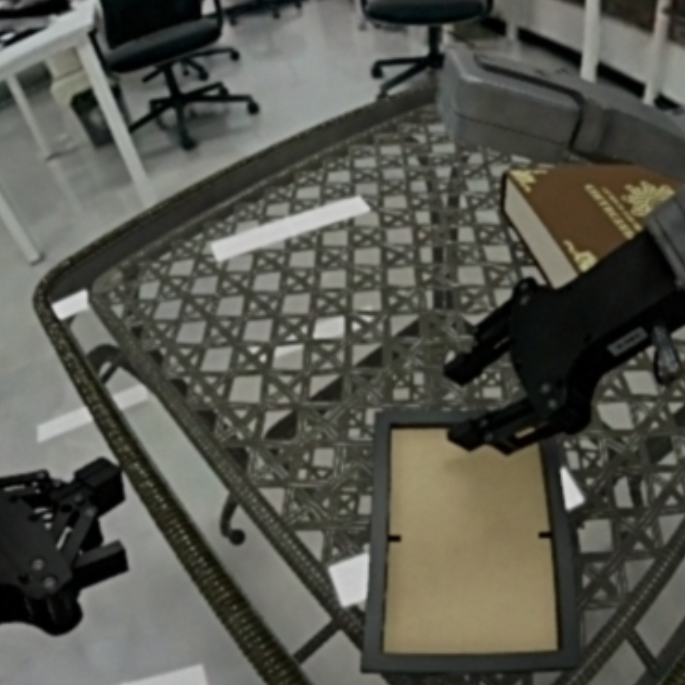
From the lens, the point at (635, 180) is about 42.0cm away.
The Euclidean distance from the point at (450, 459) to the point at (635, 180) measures 33.0cm.
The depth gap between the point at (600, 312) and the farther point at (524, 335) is 3.8cm.
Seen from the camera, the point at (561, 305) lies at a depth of 25.0cm.
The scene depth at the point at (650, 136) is 15.4cm.
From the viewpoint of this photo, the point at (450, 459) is 29.7cm away.
